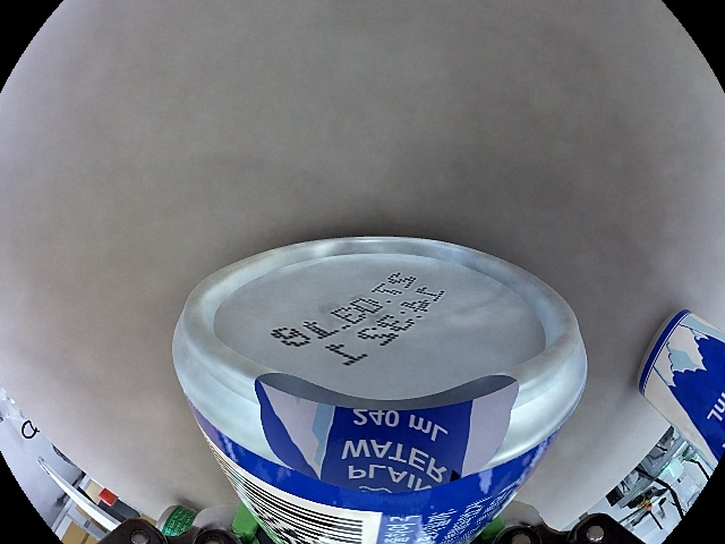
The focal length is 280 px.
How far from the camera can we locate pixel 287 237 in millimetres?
67

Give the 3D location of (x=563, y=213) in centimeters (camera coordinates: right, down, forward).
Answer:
(5.8, -1.7, 6.4)

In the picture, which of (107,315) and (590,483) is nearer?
(107,315)

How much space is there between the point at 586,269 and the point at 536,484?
14.1 centimetres

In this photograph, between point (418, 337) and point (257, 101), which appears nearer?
point (418, 337)

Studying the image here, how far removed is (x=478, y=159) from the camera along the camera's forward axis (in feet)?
0.199

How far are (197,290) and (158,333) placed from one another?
72 mm

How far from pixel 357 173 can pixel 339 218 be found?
0.037 ft

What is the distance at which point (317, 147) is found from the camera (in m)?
0.060

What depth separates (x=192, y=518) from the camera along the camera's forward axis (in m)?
0.109

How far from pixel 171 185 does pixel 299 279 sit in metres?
0.051

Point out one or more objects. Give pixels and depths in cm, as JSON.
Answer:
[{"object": "blue drink can", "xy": [369, 356], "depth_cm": 2.9}]

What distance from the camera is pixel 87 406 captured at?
0.095 meters

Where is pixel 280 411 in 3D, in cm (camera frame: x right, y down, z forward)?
(-2.1, 3.5, 6.2)

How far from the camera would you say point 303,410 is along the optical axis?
6.8 centimetres

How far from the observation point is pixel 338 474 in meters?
0.085

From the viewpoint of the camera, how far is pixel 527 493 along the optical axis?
4.51 inches

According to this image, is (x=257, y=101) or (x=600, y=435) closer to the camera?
(x=257, y=101)
